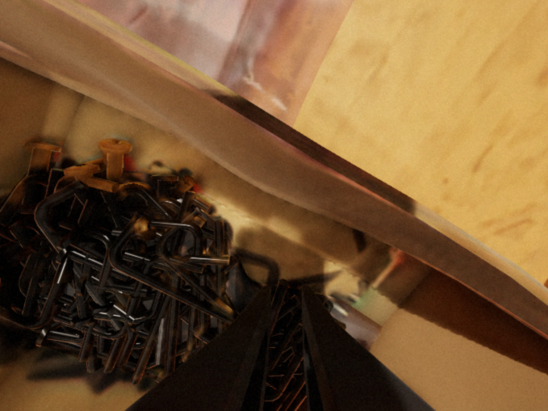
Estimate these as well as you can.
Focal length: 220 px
TCP advance needed to reach the spot at (243,214) - 1.7 centimeters
Euclidean distance to the spot at (118,164) from fingertips - 9.2 centimeters
the spot at (61,159) distance from lens - 10.5 centimeters
lateral correction for the spot at (243,214) - Left by 2.1 centimeters
the spot at (61,159) lateral position vs fingertips - Left by 10.7 centimeters
